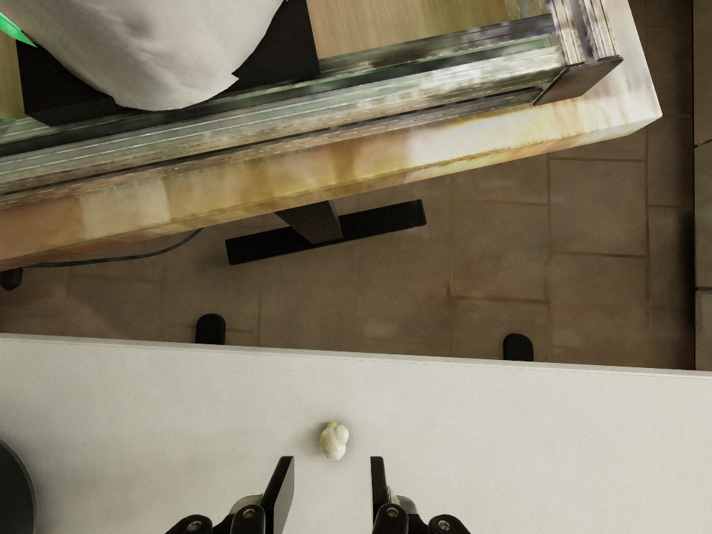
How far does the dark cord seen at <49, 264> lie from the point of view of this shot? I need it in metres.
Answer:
0.512
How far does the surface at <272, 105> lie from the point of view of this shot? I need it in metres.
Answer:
0.181
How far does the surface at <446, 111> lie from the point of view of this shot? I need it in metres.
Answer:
0.204
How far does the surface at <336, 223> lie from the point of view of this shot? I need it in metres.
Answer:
0.643
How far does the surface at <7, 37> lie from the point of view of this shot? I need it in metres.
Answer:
0.227
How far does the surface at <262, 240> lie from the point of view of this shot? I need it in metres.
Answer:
0.842
